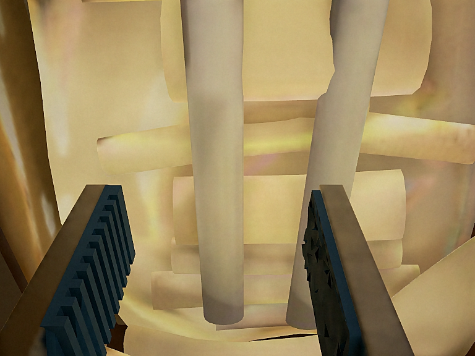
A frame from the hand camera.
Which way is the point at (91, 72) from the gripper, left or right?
left

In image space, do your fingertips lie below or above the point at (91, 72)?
below

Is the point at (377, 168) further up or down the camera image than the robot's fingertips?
up

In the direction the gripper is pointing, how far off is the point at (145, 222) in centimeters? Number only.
5.3

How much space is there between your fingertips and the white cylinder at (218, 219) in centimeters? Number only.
3.0

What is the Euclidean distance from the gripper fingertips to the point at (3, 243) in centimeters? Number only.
8.6

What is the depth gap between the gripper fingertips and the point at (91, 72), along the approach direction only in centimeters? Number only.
6.6

